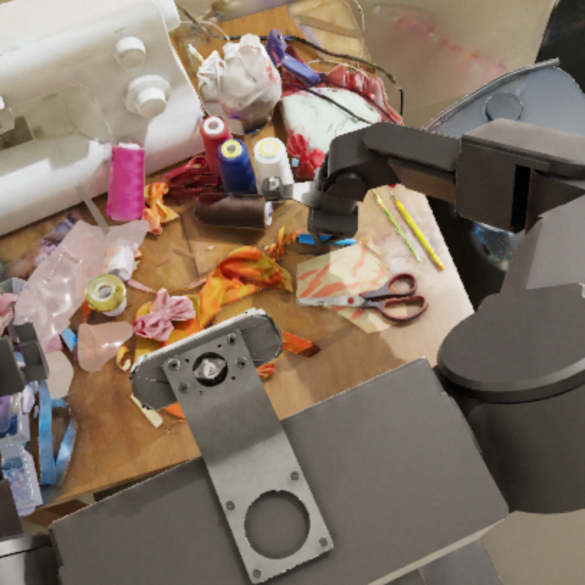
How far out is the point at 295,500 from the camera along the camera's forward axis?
18.86 inches

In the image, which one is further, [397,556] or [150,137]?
[150,137]

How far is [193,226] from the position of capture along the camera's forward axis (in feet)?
4.034

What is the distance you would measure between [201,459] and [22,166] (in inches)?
33.12

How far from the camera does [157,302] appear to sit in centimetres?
116.3

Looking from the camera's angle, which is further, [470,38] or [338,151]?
[470,38]

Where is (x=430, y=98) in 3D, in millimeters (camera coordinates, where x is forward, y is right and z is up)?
(1805, 317, 446)

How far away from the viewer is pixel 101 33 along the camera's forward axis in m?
1.054

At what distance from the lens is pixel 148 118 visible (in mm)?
1211

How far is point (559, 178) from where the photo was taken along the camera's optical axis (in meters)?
0.797

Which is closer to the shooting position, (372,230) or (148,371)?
(148,371)

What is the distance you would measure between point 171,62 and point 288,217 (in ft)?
0.940

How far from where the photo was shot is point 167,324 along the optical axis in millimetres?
1139

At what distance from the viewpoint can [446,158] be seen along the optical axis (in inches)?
35.75

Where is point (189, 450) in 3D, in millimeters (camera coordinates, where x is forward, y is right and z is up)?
(1091, -143, -218)

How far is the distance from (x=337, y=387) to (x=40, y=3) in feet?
2.162

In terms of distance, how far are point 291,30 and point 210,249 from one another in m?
0.438

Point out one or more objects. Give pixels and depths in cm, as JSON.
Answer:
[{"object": "yellowish tape roll", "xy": [105, 281], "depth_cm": 114.9}, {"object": "whitish plastic bag", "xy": [243, 101], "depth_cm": 122.8}, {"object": "light blue strap", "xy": [52, 472], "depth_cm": 107.4}, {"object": "cream fabric scrap", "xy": [334, 266], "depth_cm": 118.1}, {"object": "white sewing machine", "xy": [68, 89], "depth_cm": 124.8}]
